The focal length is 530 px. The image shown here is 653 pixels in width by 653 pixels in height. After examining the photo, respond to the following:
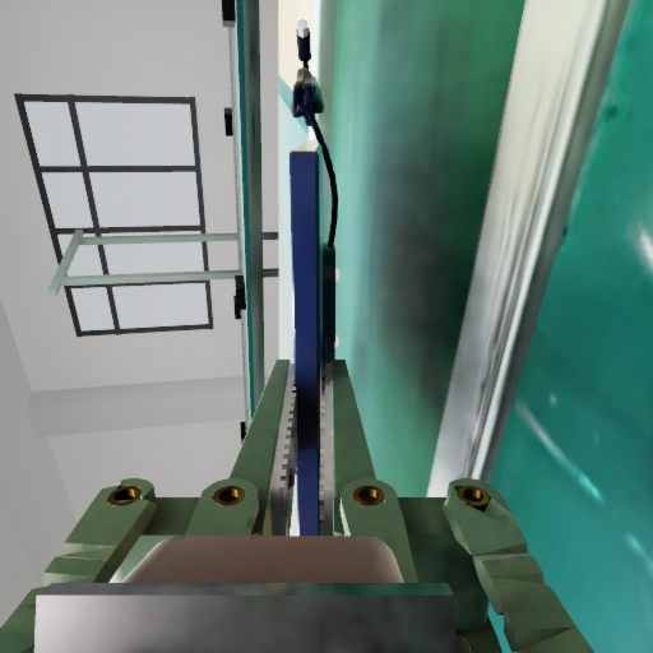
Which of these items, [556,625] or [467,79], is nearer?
[556,625]

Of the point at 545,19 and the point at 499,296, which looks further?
the point at 499,296

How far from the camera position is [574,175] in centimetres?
14.9

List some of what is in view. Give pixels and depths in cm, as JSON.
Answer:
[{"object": "thin dark panel", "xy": [308, 291], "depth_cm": 14.9}]

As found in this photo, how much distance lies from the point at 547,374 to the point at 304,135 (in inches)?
20.47

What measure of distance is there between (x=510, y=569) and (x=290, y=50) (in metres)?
0.71

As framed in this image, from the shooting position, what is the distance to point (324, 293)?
23.7cm

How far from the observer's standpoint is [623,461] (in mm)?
139

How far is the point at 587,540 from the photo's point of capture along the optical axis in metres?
0.15

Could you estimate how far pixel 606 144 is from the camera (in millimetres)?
138

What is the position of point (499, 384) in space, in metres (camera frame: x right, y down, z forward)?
(0.060, 0.020, 0.187)

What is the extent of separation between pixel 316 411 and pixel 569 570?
92mm

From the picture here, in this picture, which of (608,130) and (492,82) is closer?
(608,130)

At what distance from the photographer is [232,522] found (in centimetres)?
9.5

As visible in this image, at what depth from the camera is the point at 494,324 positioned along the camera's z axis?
0.610ft

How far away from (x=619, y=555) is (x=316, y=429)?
89 millimetres

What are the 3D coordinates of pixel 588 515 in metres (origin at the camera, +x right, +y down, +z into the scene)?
(0.076, 0.055, 0.154)

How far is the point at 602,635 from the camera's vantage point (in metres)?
0.15
